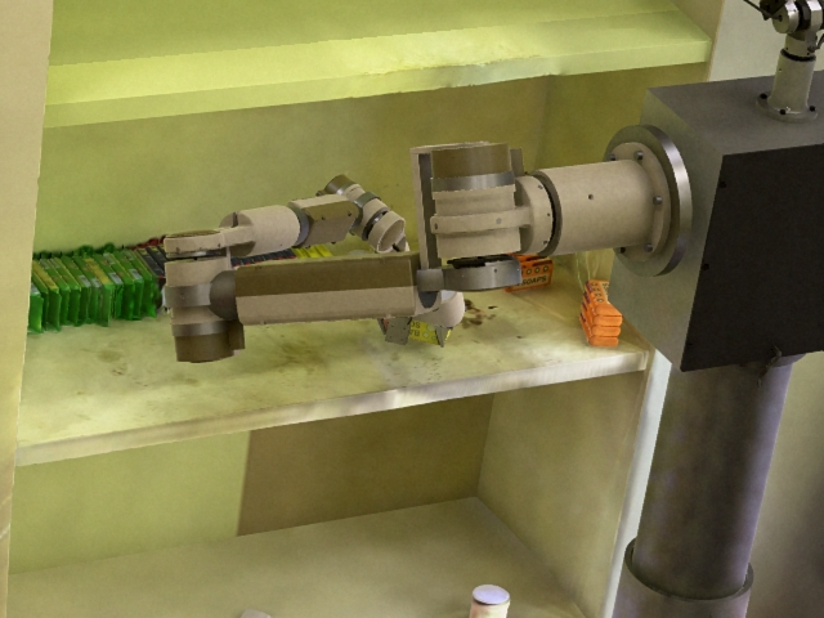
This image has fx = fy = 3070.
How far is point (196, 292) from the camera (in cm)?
336.3
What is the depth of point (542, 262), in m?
4.176
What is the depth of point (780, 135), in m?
3.315
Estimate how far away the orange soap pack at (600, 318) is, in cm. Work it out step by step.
Real size ≈ 9.0 cm
Edges: (600, 280), (600, 346)
Size in pixels = 346 - 280 = 66 px
Distance = focal length × real size / size in pixels = 3070 × 9.0 / 66 = 418.6 cm
